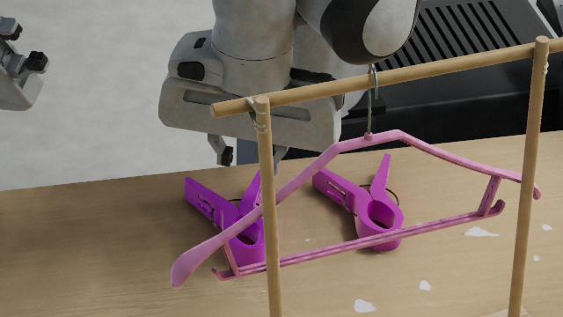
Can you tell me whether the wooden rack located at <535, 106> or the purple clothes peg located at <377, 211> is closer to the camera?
wooden rack
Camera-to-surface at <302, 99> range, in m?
1.77
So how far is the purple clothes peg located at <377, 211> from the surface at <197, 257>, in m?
0.43
